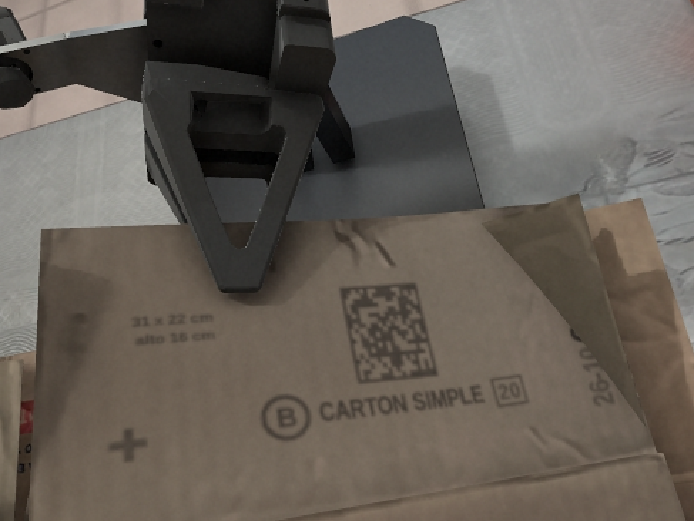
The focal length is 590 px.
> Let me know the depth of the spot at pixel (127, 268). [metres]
~0.202 m
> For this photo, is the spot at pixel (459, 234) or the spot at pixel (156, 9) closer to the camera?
The spot at pixel (156, 9)
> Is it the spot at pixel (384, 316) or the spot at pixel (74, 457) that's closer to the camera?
The spot at pixel (74, 457)
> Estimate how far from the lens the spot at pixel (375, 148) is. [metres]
~1.258 m
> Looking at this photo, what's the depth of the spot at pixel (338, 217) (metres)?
~1.223 m
